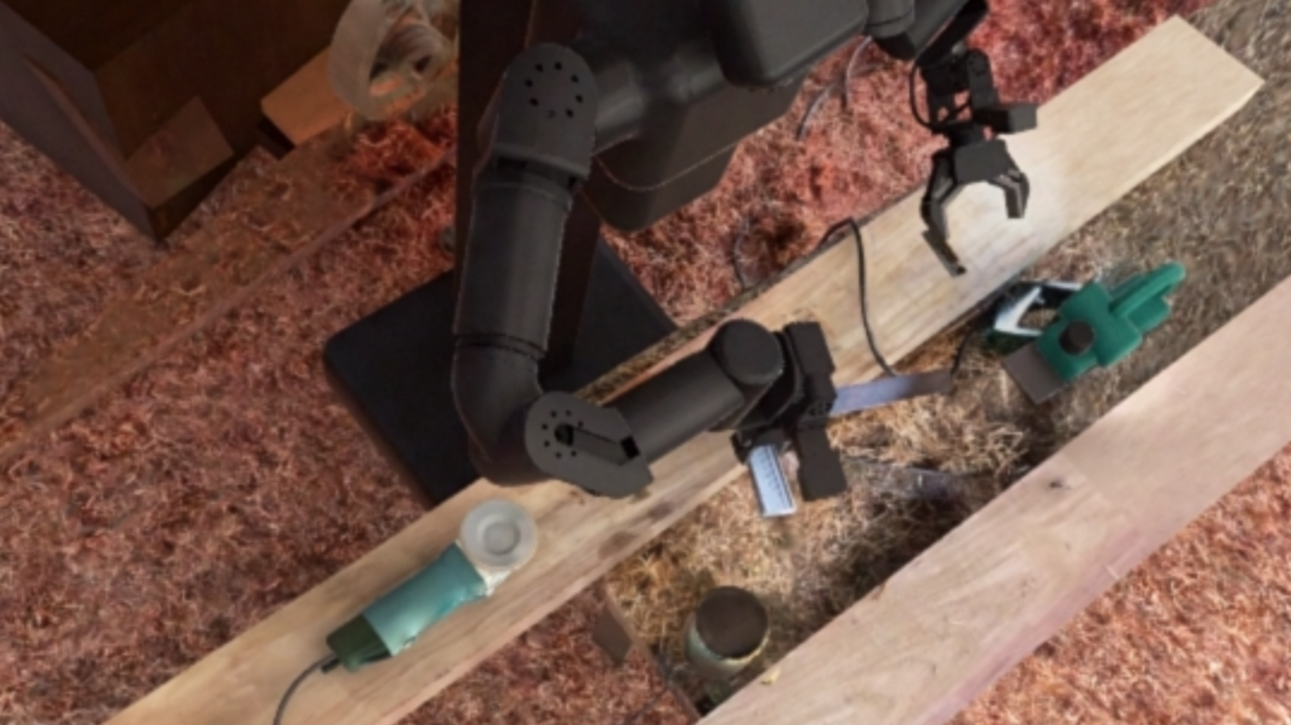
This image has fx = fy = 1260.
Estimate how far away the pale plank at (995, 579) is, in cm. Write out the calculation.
Real size ≈ 18.2 cm
Edge pixels: (956, 528), (1043, 643)
Size in the image = √((1043 − 956)² + (643 − 528)²) = 144 px
Distance from the camera = focal length × real size ÷ size in the image = 1260 × 18.2 ÷ 144 = 159.2 cm
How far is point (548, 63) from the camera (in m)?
1.118
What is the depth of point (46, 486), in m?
2.226
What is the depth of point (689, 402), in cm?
123.5
